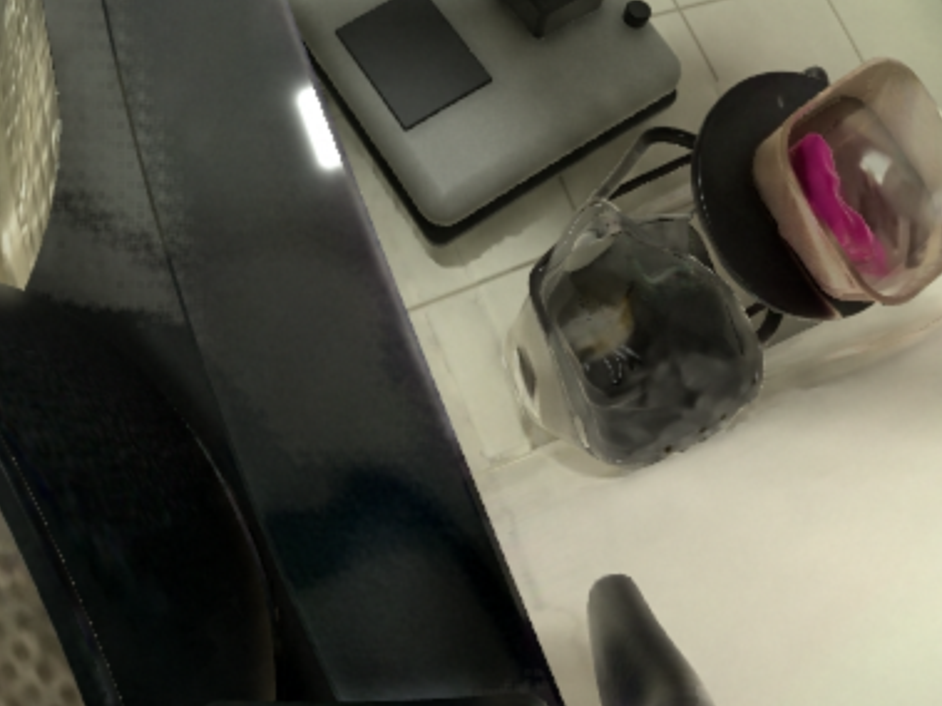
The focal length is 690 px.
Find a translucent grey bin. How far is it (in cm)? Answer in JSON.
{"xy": [654, 379], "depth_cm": 74.2}
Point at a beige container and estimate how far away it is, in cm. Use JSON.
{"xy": [918, 224], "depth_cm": 66.0}
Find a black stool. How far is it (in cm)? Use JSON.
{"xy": [729, 150], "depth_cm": 68.9}
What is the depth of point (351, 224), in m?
0.14
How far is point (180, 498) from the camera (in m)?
0.12
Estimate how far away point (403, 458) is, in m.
0.13
